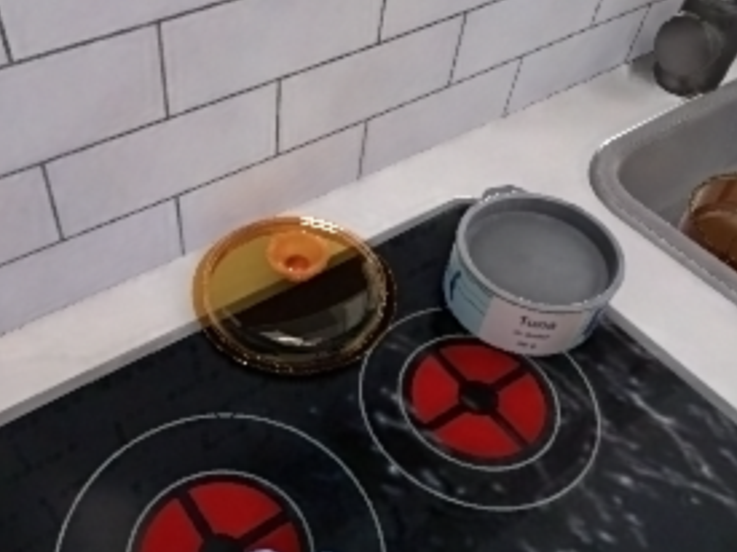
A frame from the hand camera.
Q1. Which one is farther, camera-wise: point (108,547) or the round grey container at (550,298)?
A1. The round grey container at (550,298) is farther.

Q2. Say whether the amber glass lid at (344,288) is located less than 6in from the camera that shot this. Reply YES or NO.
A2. NO

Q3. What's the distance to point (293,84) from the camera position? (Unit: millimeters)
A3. Depth: 295mm.

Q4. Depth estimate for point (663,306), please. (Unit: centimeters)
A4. Roughly 33cm.

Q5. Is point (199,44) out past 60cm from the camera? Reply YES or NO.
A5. NO

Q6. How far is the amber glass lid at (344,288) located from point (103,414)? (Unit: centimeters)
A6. About 10cm.

